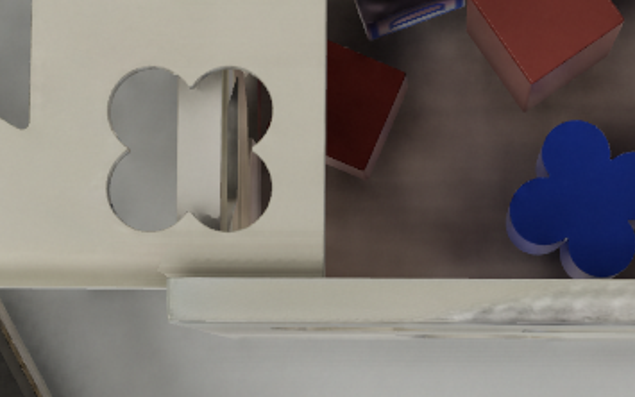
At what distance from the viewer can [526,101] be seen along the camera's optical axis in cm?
60.5

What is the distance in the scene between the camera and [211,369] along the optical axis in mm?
643

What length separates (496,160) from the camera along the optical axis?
62.9 cm

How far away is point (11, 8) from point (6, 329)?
10.6 centimetres

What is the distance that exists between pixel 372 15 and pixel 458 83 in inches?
1.59

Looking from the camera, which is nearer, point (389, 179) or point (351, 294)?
point (351, 294)

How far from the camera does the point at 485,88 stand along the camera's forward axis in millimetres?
631

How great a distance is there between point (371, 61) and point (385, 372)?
9.5 cm

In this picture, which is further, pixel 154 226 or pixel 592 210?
pixel 154 226

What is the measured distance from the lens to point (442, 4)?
2.026ft

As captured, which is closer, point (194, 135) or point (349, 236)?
point (194, 135)

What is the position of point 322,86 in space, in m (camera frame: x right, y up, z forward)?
(0.001, 0.026, 0.516)

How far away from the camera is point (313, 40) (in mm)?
517

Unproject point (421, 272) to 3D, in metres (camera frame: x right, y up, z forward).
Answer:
(0.029, -0.021, 0.628)

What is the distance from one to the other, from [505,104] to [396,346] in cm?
7.6

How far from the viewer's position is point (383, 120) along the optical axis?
0.603 metres

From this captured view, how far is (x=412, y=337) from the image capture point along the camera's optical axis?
0.609 meters
